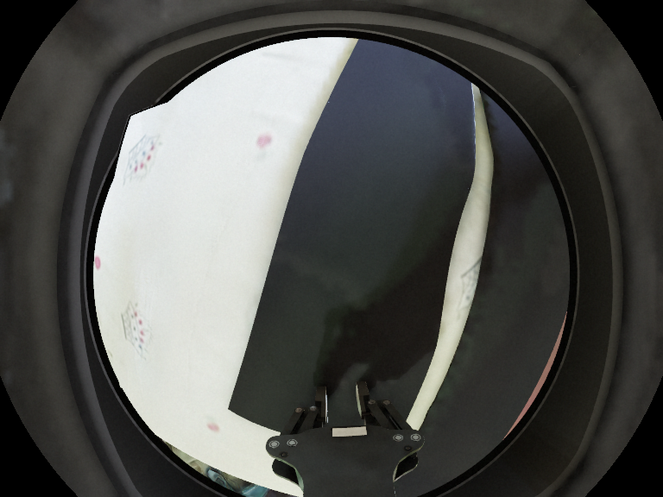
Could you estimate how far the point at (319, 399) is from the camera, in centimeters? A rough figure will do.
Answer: 16 cm
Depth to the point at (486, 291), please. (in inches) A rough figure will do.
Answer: 7 in
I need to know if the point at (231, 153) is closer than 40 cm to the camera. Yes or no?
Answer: yes
